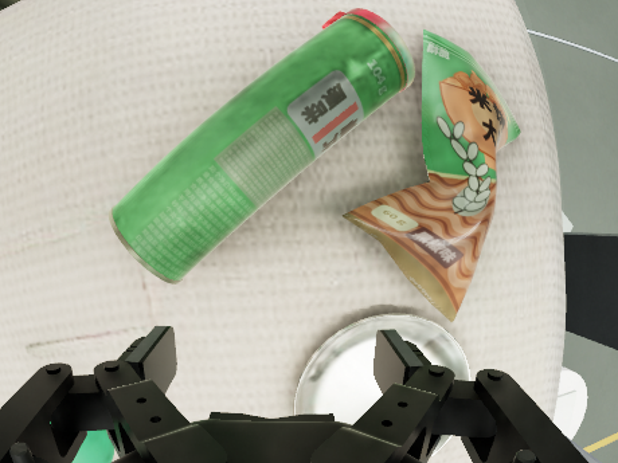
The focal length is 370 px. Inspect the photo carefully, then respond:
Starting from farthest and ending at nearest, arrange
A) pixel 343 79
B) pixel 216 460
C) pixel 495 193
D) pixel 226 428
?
pixel 495 193 → pixel 343 79 → pixel 226 428 → pixel 216 460

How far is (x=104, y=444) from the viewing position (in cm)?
21.2

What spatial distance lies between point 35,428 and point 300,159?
18.2cm

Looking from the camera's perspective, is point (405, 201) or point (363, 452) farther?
point (405, 201)

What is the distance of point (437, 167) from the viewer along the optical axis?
0.234m

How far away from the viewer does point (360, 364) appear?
0.859 feet

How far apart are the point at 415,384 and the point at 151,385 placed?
2.81 inches

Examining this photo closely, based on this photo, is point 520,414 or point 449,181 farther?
point 449,181

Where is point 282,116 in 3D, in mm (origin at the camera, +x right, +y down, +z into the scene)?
(-14, -63, 194)

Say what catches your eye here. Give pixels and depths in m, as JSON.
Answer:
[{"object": "snack bag", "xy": [437, 214], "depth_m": 0.222}, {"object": "green chips can", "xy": [239, 136], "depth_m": 0.192}]

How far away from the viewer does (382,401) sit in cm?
7.9

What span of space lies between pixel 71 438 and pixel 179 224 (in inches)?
5.00

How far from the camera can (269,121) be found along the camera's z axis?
0.193 metres

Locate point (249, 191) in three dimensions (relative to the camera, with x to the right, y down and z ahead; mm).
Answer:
(-33, -22, 202)

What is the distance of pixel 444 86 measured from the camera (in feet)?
0.782

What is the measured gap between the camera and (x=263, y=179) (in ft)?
0.665

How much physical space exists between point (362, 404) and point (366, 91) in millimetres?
222

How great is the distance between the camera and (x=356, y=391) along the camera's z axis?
0.261 m
